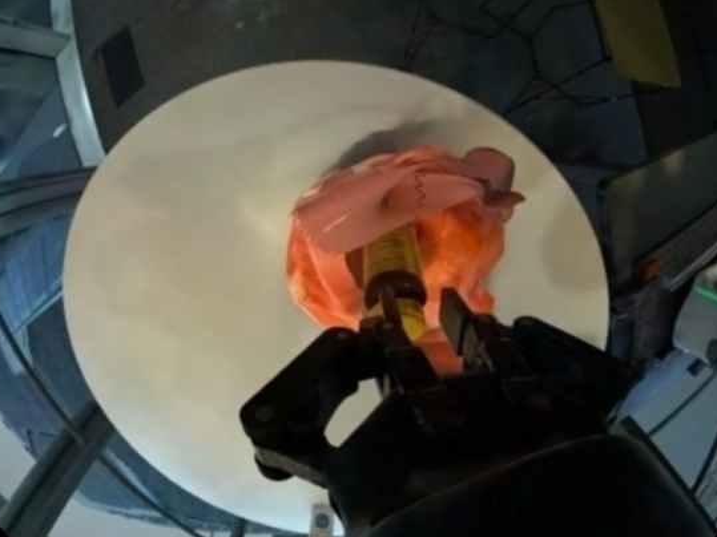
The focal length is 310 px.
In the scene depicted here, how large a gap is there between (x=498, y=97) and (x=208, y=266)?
1409 mm

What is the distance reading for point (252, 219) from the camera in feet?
0.997

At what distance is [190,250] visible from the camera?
0.316 metres

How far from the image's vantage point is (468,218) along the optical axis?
0.289 m

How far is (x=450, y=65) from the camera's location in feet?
3.728

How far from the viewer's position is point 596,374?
3.19 inches

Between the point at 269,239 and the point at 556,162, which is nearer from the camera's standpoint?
the point at 269,239

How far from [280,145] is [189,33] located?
145.3 centimetres

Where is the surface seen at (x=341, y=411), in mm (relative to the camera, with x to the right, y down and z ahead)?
(-24, 194, 394)

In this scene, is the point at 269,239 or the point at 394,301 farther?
the point at 269,239

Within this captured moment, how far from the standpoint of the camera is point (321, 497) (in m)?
0.488

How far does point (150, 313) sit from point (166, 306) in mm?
34

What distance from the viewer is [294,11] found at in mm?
1038

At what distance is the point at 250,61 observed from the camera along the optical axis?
111.8 centimetres

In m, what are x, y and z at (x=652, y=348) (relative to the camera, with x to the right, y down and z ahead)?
(0.583, 0.172, 0.415)

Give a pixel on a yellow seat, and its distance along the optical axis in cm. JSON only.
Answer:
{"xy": [640, 35], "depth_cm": 46.9}

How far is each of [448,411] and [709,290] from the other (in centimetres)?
63.9

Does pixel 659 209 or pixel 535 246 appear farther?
pixel 659 209

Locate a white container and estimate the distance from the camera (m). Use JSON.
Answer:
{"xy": [321, 512], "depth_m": 0.480}
